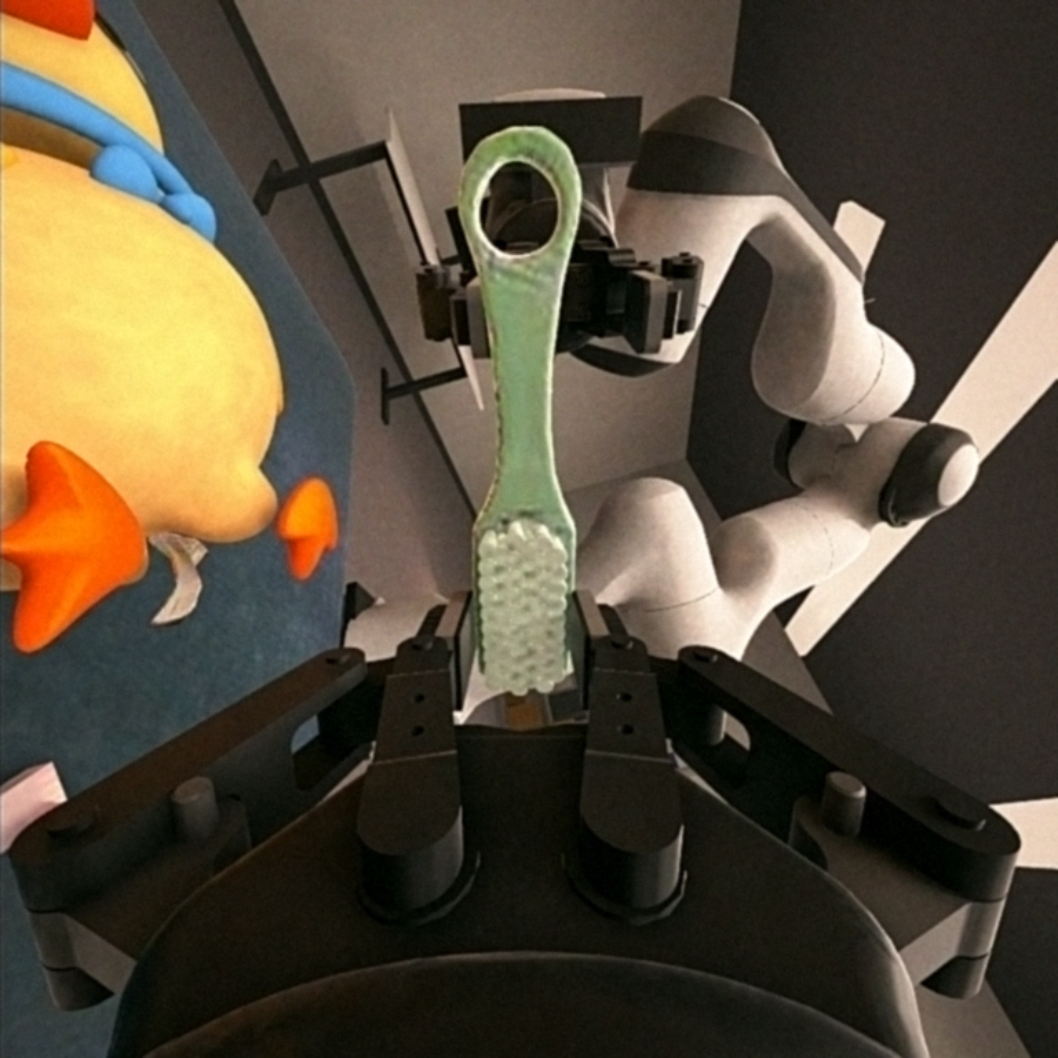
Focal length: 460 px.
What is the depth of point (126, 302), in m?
0.115
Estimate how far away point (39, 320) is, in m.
0.104
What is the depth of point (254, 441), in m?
0.156
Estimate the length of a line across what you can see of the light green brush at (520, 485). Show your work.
True span ≈ 15.2 cm
Opposite edges: (520, 126), (520, 695)
Apparent span = 695 - 126 = 569 px
